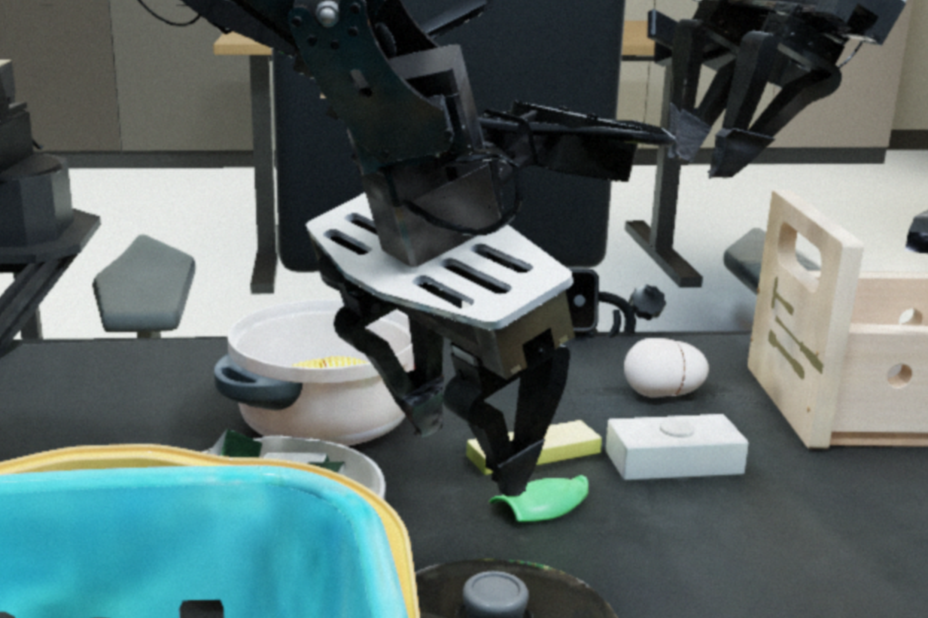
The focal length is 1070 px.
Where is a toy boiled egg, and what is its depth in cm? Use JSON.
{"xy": [650, 376], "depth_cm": 67.9}
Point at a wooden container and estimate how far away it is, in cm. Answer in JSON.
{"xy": [843, 362], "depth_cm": 61.4}
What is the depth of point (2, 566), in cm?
33.1
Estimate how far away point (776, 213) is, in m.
0.69
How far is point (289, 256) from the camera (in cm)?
138.9
